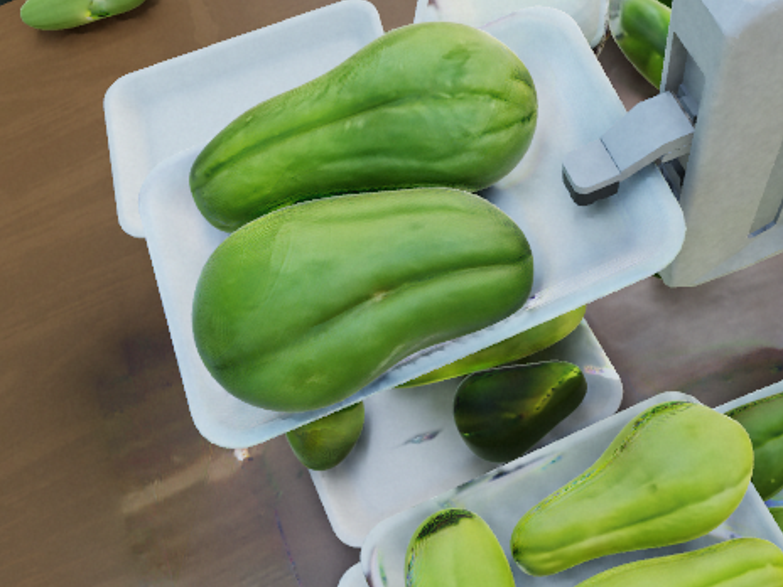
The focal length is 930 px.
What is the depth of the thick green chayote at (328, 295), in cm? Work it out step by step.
Physical span ≈ 12.2 cm
Endpoints: (201, 359), (501, 209)
Apparent span = sqrt((501 - 201)^2 + (359 - 209)^2) = 335 px
Distance from the camera = focal length * physical span / apparent span = 930 * 12.2 / 335 = 33.9 cm
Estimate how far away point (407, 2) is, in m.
0.748
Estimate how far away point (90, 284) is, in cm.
69.4
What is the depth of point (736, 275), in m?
0.619
